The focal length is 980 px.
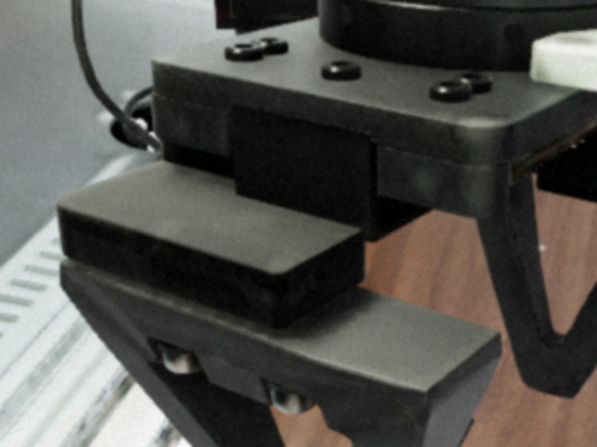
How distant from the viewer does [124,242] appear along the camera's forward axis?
0.14 metres

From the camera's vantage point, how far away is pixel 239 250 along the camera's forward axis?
135 mm

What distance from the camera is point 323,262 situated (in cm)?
13.4

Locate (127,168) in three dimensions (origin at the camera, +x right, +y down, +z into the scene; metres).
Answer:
(-0.087, -0.029, 0.543)

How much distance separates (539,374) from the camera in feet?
0.81

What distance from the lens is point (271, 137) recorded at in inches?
5.75

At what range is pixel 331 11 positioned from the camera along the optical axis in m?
0.17

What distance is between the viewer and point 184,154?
0.547ft

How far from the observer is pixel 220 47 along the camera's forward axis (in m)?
0.17

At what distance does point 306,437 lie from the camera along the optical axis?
38.2 cm
